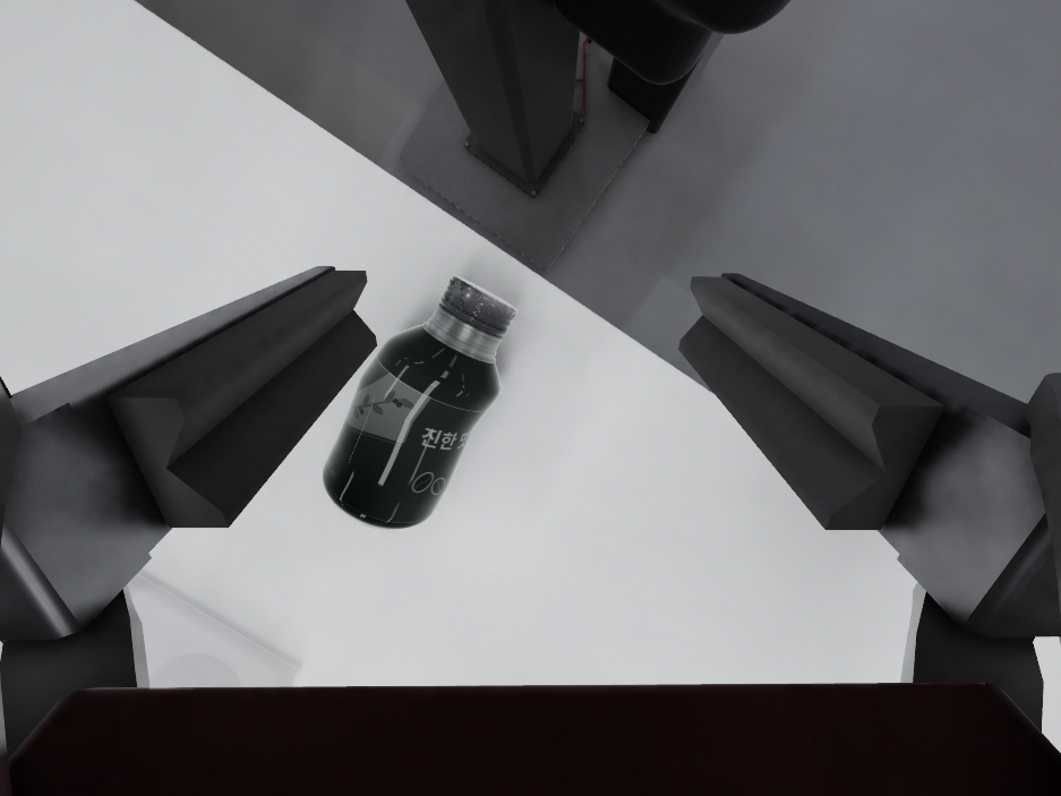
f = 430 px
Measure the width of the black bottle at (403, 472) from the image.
6.2 cm.
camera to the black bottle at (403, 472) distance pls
20.7 cm.
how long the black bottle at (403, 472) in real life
11.3 cm.
